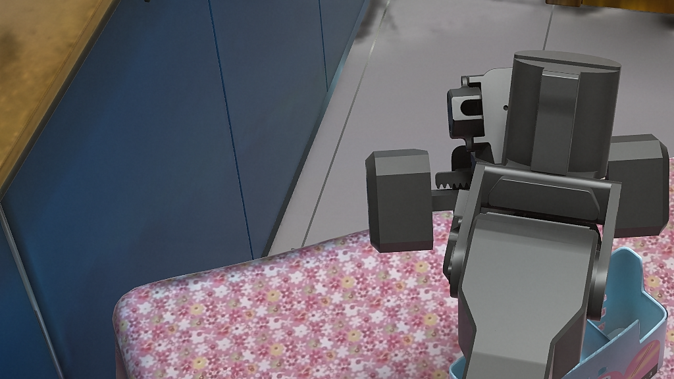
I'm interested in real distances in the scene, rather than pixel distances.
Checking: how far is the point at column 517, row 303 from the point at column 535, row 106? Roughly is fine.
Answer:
About 12 centimeters.
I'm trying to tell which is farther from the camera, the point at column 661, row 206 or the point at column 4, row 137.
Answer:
The point at column 4, row 137.
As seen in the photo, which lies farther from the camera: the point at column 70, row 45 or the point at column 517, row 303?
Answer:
The point at column 70, row 45.
